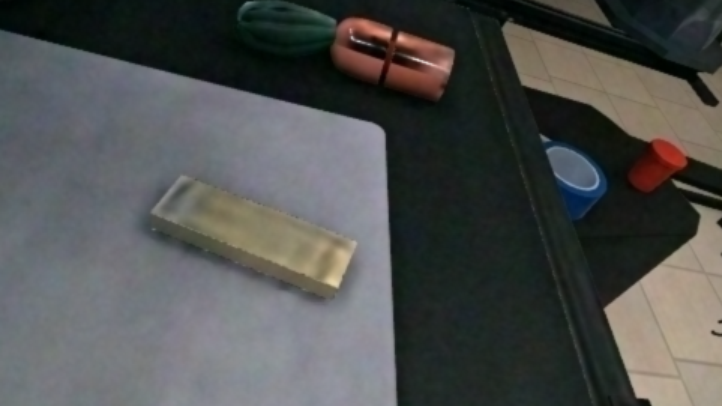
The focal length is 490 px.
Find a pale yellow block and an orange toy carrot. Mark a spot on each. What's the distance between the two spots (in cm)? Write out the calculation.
Pale yellow block: at (249, 230), depth ≈ 19.7 cm
Orange toy carrot: at (365, 60), depth ≈ 30.2 cm
Offset across the image ≈ 11.3 cm
Depth offset = 30.2 - 19.7 = 10.5 cm
Straight-line distance = sqrt(offset across the image^2 + depth offset^2) = sqrt(11.3^2 + 10.5^2) = 15.4 cm
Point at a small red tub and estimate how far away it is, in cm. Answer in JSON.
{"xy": [671, 160], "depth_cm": 69.5}
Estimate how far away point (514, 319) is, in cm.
23.7
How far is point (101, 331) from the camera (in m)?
0.166
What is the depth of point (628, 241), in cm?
67.7
